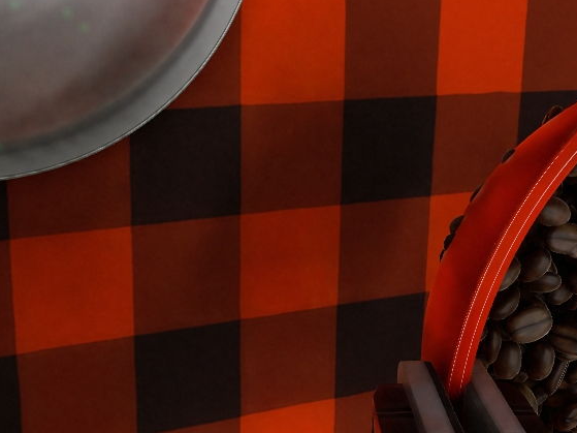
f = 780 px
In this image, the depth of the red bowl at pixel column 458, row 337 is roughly 150mm.
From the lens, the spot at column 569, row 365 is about 205mm away.
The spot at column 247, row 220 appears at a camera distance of 286mm.
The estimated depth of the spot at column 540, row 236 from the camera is 190mm.
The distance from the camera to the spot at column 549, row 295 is 195mm.
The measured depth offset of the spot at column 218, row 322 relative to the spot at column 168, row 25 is 70mm.
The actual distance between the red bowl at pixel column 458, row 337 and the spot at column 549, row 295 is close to 56mm.
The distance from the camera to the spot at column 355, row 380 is 317mm.
